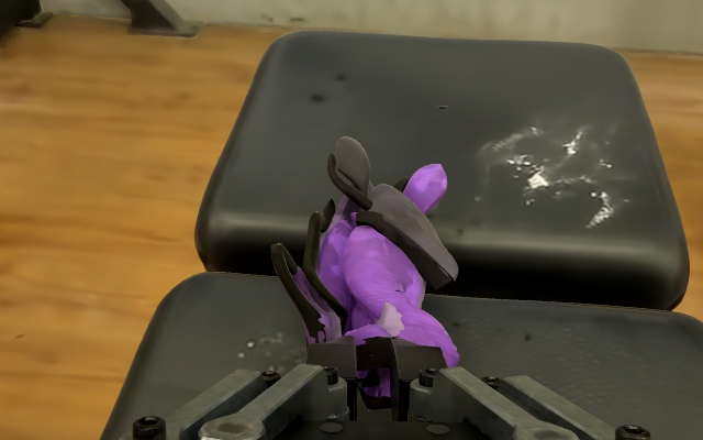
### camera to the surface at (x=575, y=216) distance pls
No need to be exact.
0.35 m

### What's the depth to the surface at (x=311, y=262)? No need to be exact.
0.25 m

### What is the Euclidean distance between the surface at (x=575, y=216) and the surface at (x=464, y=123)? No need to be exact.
0.09 m

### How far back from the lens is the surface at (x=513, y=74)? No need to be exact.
0.44 m

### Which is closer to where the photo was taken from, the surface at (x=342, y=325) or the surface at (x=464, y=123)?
the surface at (x=342, y=325)

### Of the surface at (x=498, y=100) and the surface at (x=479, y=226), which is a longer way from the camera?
the surface at (x=498, y=100)

